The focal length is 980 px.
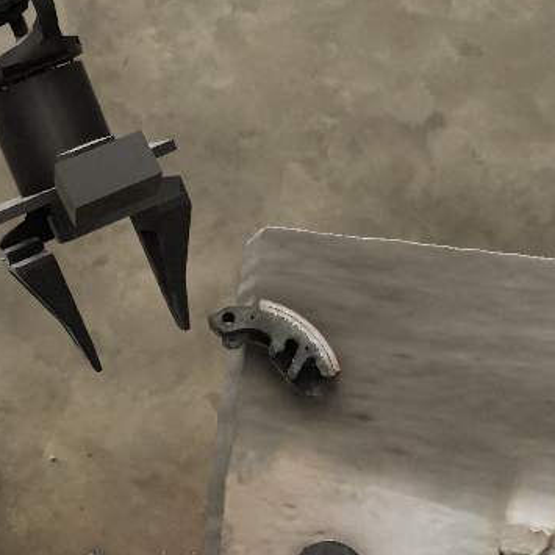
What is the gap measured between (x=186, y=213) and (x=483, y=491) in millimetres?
254

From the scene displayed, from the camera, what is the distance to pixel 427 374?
62.7 centimetres

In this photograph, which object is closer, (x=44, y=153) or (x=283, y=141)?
(x=44, y=153)

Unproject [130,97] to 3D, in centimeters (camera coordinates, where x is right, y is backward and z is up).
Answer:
(-18.7, -125.2, 22.8)

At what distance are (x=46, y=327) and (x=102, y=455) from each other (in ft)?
0.561

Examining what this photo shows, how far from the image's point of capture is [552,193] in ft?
3.955

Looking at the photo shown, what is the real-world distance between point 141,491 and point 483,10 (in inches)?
29.23

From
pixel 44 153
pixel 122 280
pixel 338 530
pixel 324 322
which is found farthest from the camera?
pixel 122 280

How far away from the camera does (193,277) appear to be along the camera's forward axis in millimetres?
1164

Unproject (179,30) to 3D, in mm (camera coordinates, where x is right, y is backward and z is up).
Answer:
(-129, -1288, 318)

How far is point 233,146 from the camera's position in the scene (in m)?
1.227

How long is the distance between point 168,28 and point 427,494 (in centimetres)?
85.9

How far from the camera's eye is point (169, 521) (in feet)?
3.473

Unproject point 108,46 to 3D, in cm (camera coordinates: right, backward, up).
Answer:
(-21.9, -127.9, 29.9)

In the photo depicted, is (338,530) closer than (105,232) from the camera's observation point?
Yes

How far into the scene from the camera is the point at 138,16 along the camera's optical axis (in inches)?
51.00

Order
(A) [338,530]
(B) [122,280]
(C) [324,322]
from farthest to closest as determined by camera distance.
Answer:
(B) [122,280] → (C) [324,322] → (A) [338,530]

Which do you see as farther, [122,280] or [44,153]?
[122,280]

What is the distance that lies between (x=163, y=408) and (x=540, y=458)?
57.6 cm

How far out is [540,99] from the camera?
4.105 ft

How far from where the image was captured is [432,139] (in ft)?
4.038

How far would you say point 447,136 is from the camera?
123.2 centimetres

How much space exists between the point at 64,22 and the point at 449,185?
54.0cm
